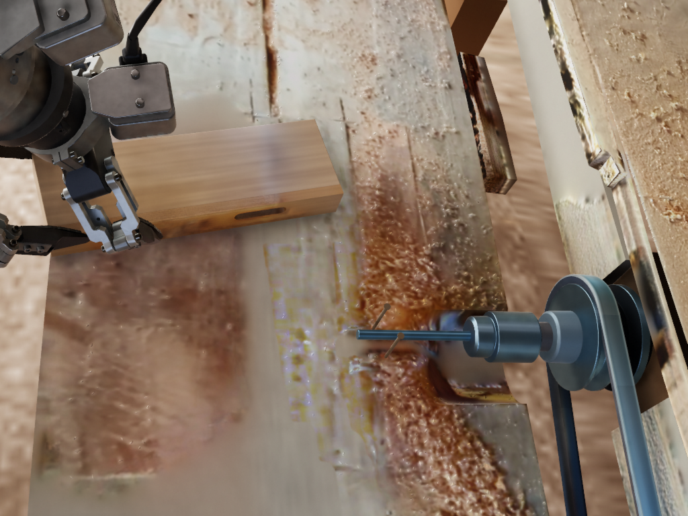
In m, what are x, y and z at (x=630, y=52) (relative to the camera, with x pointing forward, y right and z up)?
(0.870, 0.272, 0.196)

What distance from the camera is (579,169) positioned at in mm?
861

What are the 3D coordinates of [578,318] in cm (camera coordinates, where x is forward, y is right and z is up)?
(75.7, 19.4, -5.0)

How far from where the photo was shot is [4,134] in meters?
0.528

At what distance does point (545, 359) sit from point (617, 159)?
0.604 feet

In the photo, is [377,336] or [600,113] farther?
[600,113]

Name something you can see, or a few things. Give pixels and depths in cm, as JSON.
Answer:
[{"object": "blue-grey pulley", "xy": [579, 320], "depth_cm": 75.7}]

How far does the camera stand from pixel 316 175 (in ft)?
2.545

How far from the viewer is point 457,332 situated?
74.3 centimetres

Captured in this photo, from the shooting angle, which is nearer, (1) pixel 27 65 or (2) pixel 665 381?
(1) pixel 27 65

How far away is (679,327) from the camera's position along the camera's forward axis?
737 mm

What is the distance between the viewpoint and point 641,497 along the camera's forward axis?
673mm

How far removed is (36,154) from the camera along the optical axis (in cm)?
57.8

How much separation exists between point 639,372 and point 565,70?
29.2cm

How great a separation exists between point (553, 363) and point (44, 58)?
492mm

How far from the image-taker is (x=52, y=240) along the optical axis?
0.668 meters

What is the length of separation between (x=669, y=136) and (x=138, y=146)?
18.33 inches

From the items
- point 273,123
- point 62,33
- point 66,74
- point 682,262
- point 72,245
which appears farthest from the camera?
point 273,123
